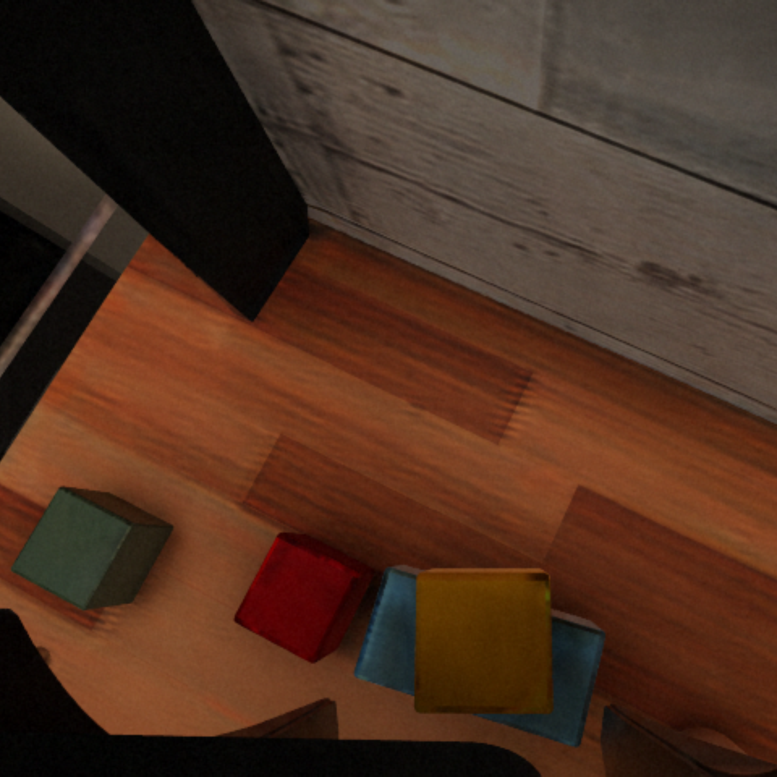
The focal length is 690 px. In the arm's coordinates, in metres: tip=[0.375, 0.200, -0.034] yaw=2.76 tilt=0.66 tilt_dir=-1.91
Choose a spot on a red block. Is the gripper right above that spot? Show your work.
Red block: pixel (308, 611)
Where the gripper would land: (473, 697)
Gap right in the image ~ -0.052 m
Gap up in the image ~ 0.018 m
Image right, in the arm's axes = (cos(yaw), sin(yaw)) = (cos(2.76), sin(2.76)) = (-0.928, 0.372)
Image up, in the arm's axes = (-sin(yaw), cos(yaw)) = (-0.372, -0.928)
Move = gap right * image right + gap up * image up = -0.052 * (-0.928, 0.372) + 0.018 * (-0.372, -0.928) = (0.042, -0.036) m
New position = tip + move = (0.375, 0.200) + (0.042, -0.036) = (0.417, 0.164) m
Length of the move = sqrt(0.042**2 + (-0.036)**2) = 0.055 m
Lined up (within 0.02 m)? 0.055 >= 0.02, so no
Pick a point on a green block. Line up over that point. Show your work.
Green block: pixel (86, 525)
Where the gripper would land: (473, 697)
Gap right in the image ~ -0.124 m
Gap up in the image ~ 0.042 m
Image right, in the arm's axes = (cos(yaw), sin(yaw)) = (cos(2.76), sin(2.76)) = (-0.928, 0.372)
Image up, in the arm's axes = (-sin(yaw), cos(yaw)) = (-0.372, -0.928)
Move = gap right * image right + gap up * image up = -0.124 * (-0.928, 0.372) + 0.042 * (-0.372, -0.928) = (0.099, -0.085) m
New position = tip + move = (0.375, 0.200) + (0.099, -0.085) = (0.474, 0.115) m
Length of the move = sqrt(0.099**2 + (-0.085)**2) = 0.130 m
Lined up before moving (within 0.02 m)? 0.130 >= 0.02, so no
